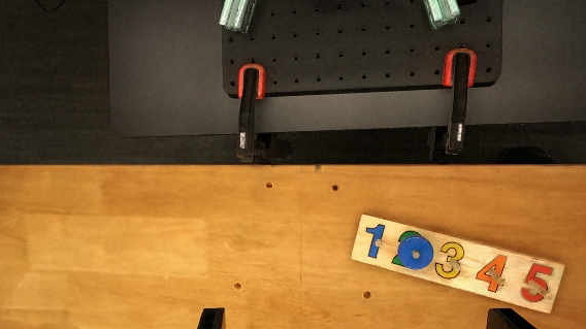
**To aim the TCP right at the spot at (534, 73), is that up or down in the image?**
up

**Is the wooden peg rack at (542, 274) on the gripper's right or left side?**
right

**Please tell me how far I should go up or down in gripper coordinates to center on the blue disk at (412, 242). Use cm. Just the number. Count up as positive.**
-7.2

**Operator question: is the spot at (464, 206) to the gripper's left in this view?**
no

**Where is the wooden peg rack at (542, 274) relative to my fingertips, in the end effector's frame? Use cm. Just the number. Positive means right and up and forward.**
+26.5, -10.0, +31.4

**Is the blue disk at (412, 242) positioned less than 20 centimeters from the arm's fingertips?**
no

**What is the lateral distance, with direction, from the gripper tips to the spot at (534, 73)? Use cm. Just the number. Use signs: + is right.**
+25.6

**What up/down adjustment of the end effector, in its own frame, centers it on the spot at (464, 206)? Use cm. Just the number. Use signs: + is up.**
-3.5

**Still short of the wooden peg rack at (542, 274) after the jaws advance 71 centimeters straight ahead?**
no

